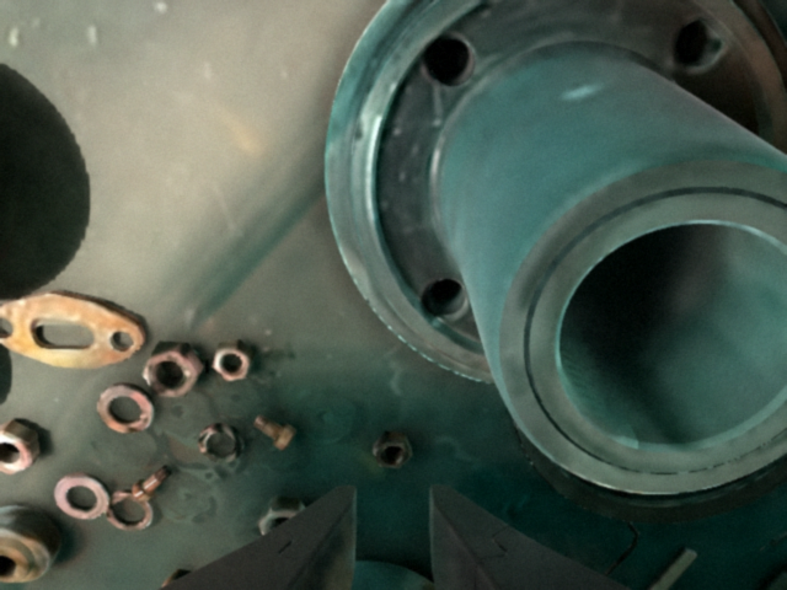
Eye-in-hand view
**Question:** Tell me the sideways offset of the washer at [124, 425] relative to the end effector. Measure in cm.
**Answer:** 6.7 cm to the left

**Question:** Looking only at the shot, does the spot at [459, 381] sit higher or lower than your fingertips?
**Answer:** Higher

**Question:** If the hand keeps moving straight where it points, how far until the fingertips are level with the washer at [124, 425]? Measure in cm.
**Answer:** 1.9 cm

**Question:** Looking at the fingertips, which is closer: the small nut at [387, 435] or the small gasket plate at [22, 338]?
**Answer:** The small nut

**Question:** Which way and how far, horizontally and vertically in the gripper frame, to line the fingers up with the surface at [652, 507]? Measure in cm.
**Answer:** 6.8 cm to the right; 1.7 cm down

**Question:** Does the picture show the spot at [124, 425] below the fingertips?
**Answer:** No

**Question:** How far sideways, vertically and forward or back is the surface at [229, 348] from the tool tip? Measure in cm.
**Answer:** 3.8 cm to the left; 3.1 cm up; 1.5 cm forward

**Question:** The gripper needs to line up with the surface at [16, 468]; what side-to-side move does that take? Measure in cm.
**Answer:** 9.4 cm to the left

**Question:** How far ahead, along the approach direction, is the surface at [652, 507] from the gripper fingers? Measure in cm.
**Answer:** 2.2 cm

